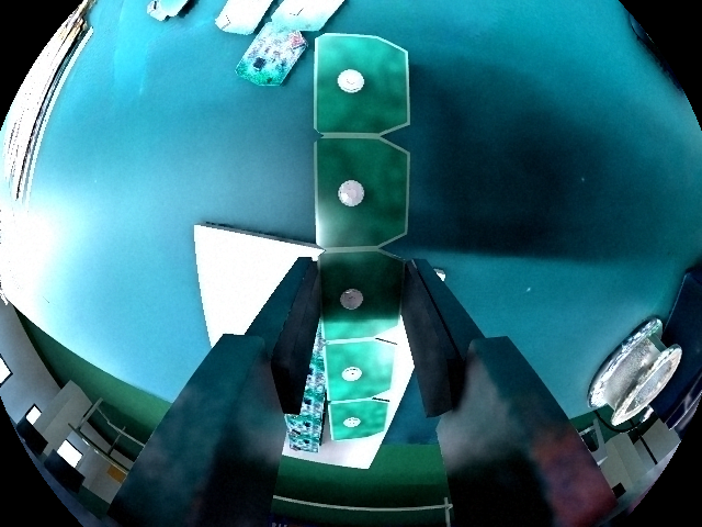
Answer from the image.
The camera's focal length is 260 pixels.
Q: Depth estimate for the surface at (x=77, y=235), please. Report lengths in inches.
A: 5.0 inches
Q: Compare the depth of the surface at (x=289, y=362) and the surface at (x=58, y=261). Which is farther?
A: The surface at (x=58, y=261)
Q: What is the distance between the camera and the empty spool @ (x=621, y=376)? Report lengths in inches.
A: 4.6 inches
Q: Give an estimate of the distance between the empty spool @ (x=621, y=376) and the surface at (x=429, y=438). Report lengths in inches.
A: 7.1 inches
